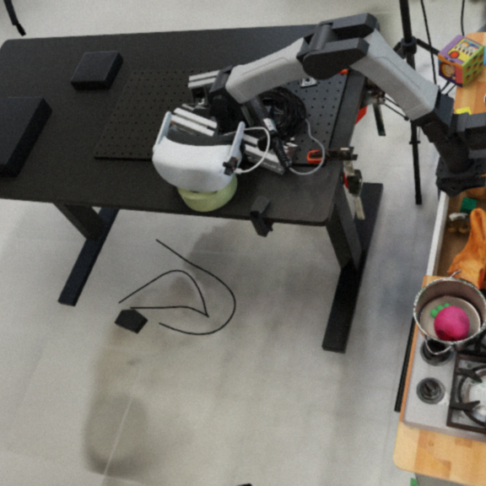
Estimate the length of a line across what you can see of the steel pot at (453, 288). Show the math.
Real span ≈ 13.5 cm
Edge pixels: (437, 279), (466, 348)
Span in pixels = √((466 − 437)² + (348 − 279)²) = 75 px
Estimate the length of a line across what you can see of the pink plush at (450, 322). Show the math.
Real span ≈ 6.3 cm
Edge pixels: (433, 326), (468, 318)
Span in pixels = √((468 − 433)² + (326 − 318)²) = 36 px
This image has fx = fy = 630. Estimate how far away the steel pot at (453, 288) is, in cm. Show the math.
Depth = focal length × real span / span in pixels = 630 × 13.5 / 75 = 113.4 cm
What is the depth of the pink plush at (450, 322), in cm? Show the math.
Depth = focal length × real span / span in pixels = 630 × 6.3 / 36 = 110.2 cm
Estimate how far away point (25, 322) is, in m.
2.33
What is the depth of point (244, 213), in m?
1.38
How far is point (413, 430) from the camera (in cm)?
116.0
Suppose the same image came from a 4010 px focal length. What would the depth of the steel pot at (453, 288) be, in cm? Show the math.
Depth = focal length × real span / span in pixels = 4010 × 13.5 / 75 = 721.8 cm
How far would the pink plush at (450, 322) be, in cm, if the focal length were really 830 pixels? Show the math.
Depth = focal length × real span / span in pixels = 830 × 6.3 / 36 = 145.2 cm
